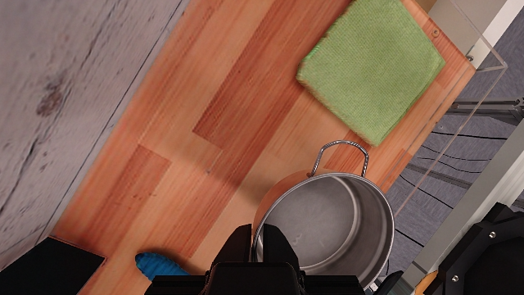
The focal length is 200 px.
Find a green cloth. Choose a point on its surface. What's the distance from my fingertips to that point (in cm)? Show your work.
Where the fingertips would meet: pixel (257, 235), depth: about 14.1 cm
Green cloth: pixel (372, 78), depth: about 18.1 cm
Ahead = object depth - fingertip depth = 18.1 - 14.1 = 4.0 cm
Right of the fingertips: about 10.1 cm
Down from the fingertips: about -12.3 cm
Distance = sqrt(ahead^2 + right^2 + down^2) = sqrt(4.0^2 + 10.1^2 + (-12.3)^2) = 16.4 cm
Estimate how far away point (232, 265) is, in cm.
7.0
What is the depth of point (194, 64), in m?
0.162
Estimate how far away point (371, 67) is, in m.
0.180
